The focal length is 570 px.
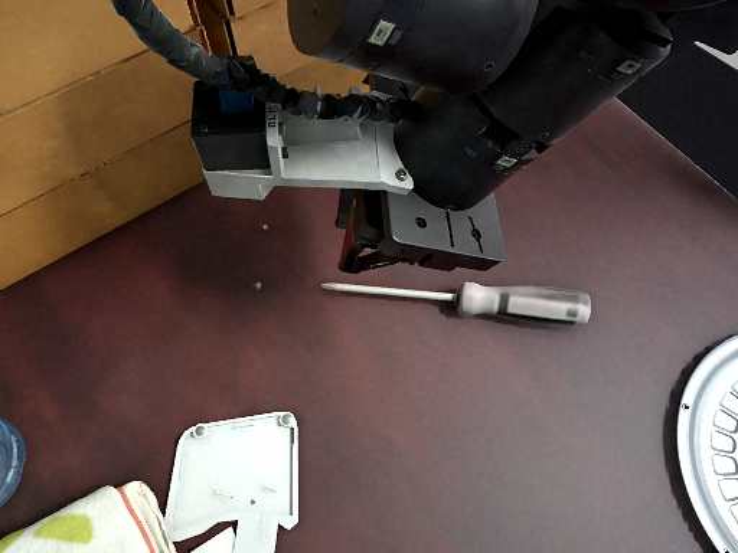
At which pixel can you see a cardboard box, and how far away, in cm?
(116,200), 40.3 cm

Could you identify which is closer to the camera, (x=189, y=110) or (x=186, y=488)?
(x=186, y=488)

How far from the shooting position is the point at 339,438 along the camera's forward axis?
1.185ft

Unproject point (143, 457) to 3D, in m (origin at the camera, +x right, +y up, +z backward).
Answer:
(-0.140, -0.112, -0.354)

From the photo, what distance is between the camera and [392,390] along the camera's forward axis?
375 millimetres

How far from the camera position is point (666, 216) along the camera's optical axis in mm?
439

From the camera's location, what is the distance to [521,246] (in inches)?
16.74

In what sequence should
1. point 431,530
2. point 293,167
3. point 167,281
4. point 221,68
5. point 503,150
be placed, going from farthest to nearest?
point 167,281 > point 431,530 > point 293,167 > point 503,150 > point 221,68

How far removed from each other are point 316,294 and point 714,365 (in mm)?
272

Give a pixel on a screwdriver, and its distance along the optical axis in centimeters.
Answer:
[567, 313], 37.7 centimeters

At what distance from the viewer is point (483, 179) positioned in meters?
0.243

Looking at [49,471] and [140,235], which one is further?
[140,235]

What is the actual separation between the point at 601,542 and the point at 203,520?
0.771 feet

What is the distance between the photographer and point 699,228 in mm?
436

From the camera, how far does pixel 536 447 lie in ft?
1.185

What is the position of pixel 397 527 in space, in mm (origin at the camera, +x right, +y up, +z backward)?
(17, -149, -339)

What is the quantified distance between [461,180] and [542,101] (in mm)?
51

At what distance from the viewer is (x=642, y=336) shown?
396 mm

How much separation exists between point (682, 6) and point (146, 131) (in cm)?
32.1
